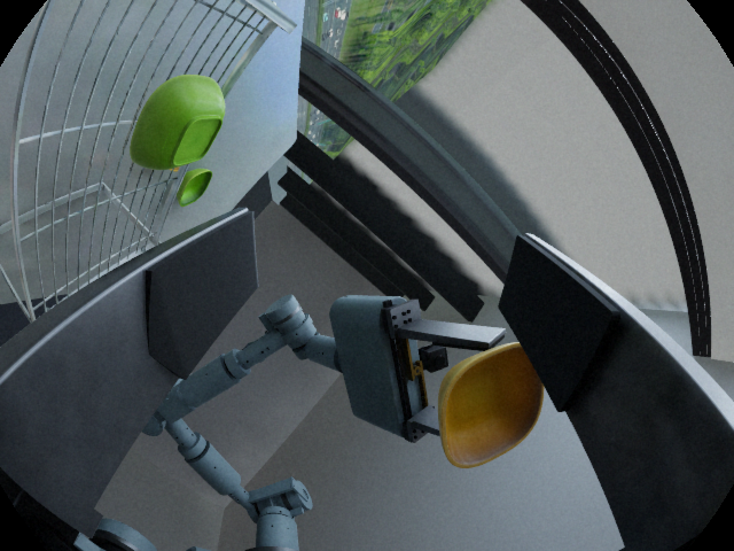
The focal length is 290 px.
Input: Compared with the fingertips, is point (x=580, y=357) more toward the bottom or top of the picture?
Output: Bottom.
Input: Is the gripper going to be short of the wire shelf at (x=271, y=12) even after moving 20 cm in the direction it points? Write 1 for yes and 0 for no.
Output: 0
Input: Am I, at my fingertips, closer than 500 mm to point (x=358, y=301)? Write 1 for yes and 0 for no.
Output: 1
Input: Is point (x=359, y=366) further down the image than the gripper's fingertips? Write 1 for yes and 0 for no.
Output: 1.
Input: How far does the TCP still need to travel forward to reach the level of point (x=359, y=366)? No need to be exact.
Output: 14 cm.
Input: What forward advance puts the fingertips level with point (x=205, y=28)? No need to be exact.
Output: 27 cm.
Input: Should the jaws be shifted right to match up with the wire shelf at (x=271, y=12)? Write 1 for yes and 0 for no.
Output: 0
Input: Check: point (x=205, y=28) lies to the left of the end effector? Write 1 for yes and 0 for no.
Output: 1
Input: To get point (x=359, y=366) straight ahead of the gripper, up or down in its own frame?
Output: Down.
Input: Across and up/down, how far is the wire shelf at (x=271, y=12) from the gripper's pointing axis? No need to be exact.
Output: Left by 9 cm and up by 16 cm.
